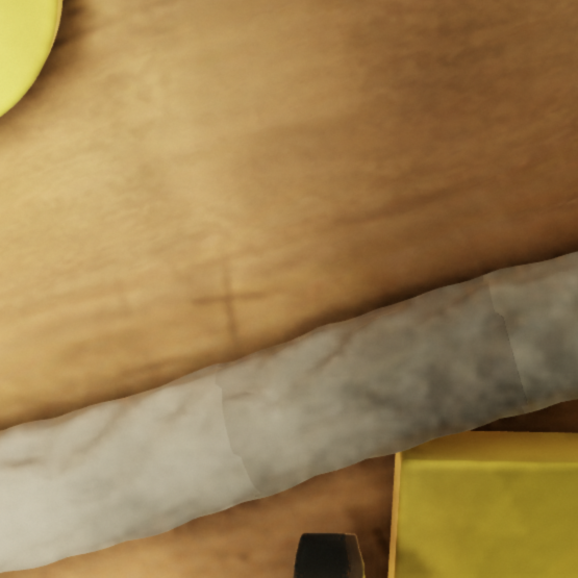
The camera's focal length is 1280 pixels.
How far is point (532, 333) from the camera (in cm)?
15.4
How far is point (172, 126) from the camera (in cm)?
16.4
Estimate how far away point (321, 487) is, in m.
0.176
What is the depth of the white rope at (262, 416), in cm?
16.5
